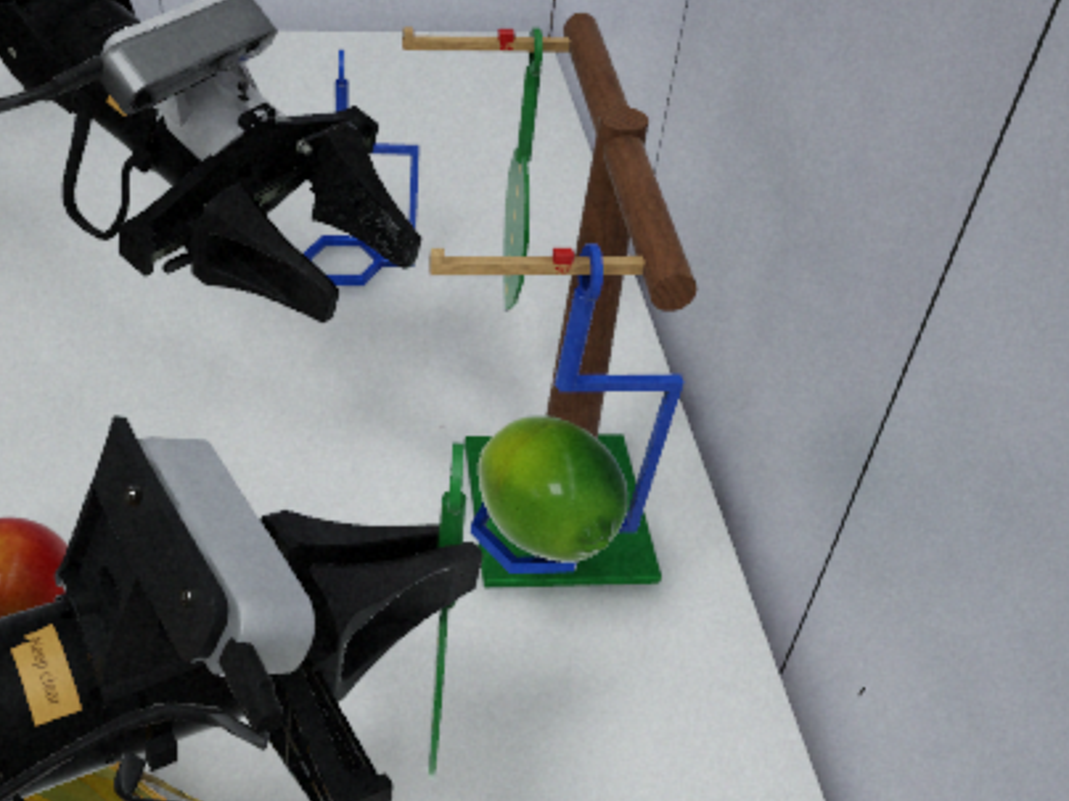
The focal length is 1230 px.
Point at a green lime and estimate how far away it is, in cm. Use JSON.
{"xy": [554, 471], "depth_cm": 58.9}
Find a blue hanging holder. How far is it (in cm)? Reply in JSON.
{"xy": [588, 284], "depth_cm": 53.8}
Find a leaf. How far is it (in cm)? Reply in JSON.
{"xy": [517, 228], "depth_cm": 74.7}
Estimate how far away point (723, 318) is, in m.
0.813
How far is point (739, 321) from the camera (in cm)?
78.4
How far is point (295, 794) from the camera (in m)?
0.636
